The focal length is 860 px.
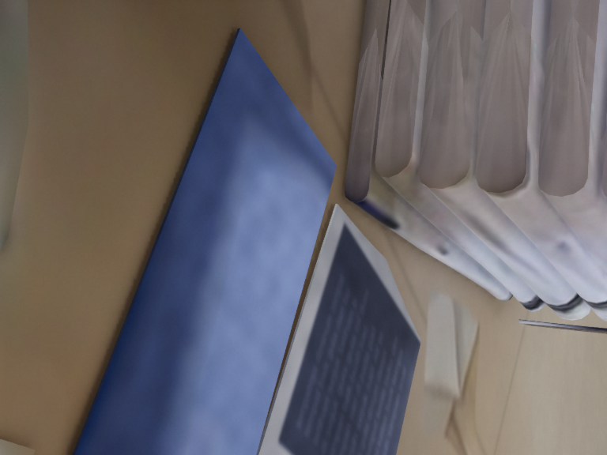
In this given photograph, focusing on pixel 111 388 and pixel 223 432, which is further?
pixel 223 432

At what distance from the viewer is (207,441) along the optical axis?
0.683 ft

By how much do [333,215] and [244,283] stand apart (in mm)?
53

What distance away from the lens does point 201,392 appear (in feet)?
0.68

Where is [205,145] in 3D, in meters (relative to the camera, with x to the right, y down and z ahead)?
(-0.024, -0.020, 0.210)

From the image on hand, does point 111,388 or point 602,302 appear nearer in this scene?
point 111,388

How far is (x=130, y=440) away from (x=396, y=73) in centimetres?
15.0

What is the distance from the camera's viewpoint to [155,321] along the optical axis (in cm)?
19.3

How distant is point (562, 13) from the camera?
0.917ft

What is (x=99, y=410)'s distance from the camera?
0.581 feet

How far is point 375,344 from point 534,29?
0.375 feet

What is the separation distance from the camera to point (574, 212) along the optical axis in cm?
27.9

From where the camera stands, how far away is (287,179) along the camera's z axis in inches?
9.57

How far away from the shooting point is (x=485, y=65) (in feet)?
0.89

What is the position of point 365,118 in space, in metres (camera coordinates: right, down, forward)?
(0.020, -0.035, 0.280)

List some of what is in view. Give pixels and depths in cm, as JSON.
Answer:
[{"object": "blue flyer", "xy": [249, 144], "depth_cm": 22.7}]

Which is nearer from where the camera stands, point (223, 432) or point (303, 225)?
point (223, 432)
